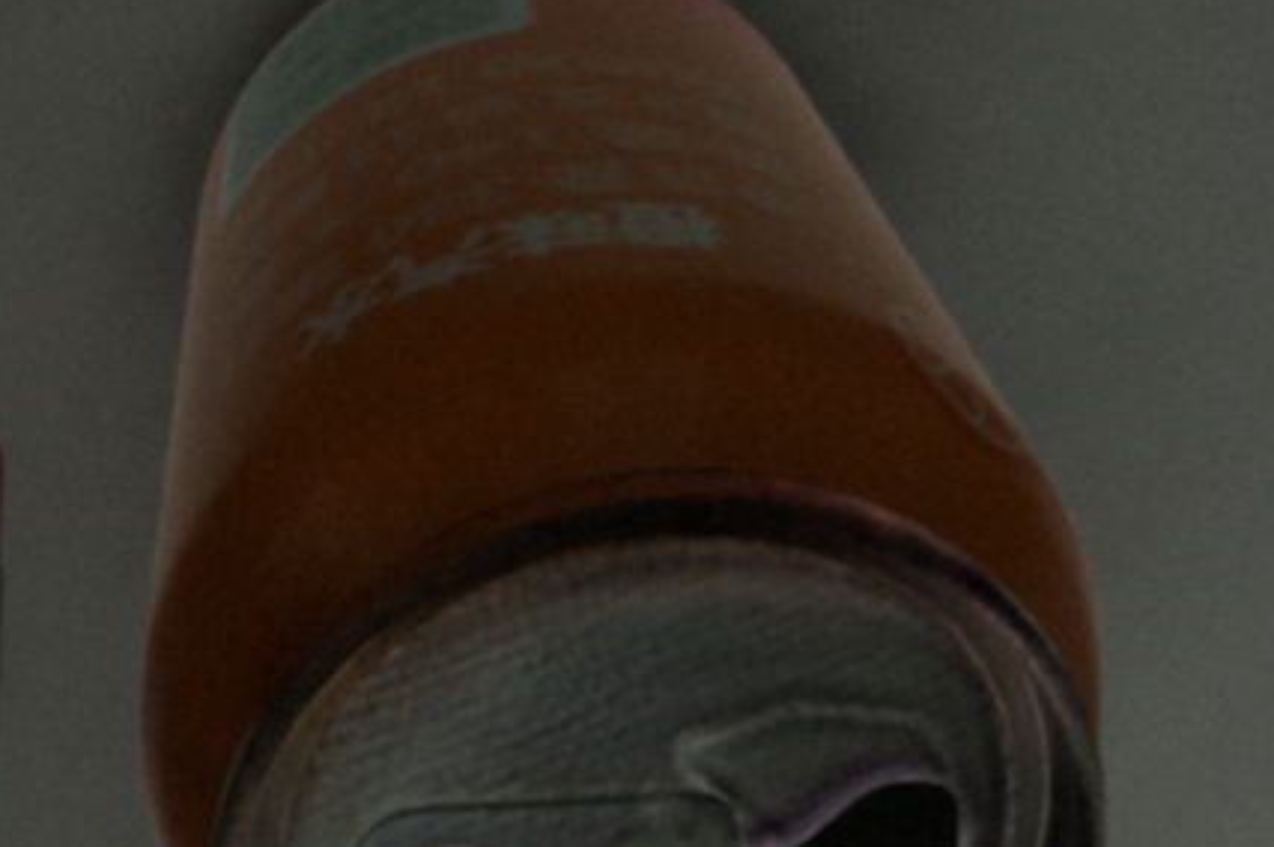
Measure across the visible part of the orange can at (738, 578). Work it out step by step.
Real size ≈ 5.9 cm
Endpoints: (152, 578), (1091, 578)
Size in pixels = 1091 - 152 = 939 px
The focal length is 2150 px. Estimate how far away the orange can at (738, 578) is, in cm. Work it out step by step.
Depth = focal length · real size / size in pixels = 2150 · 5.9 / 939 = 13.5 cm
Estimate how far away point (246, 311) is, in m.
0.155
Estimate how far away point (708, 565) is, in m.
0.125
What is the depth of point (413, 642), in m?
0.125
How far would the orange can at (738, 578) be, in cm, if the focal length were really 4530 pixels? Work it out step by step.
Depth = focal length · real size / size in pixels = 4530 · 5.9 / 939 = 28.5 cm
